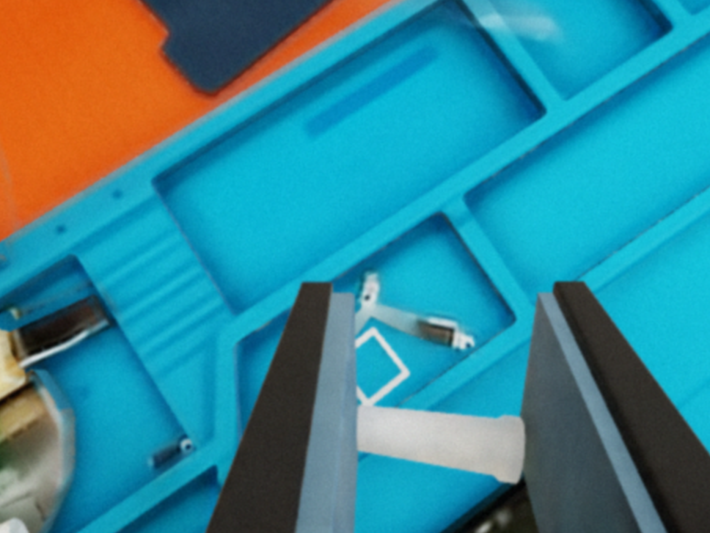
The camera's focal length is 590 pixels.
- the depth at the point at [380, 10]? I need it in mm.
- Depth: 152 mm.
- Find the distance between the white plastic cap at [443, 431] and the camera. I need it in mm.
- It's 87 mm away.
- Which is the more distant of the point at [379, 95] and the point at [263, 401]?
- The point at [379, 95] is the more distant one.
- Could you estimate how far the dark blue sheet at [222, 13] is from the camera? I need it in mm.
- It's roughly 157 mm from the lens.
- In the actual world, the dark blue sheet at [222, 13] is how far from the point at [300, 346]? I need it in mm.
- Straight line: 120 mm.
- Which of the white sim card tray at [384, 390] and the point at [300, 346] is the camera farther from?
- The white sim card tray at [384, 390] is further away.
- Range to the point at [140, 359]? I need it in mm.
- I'd estimate 140 mm.
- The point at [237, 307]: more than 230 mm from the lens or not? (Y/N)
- N
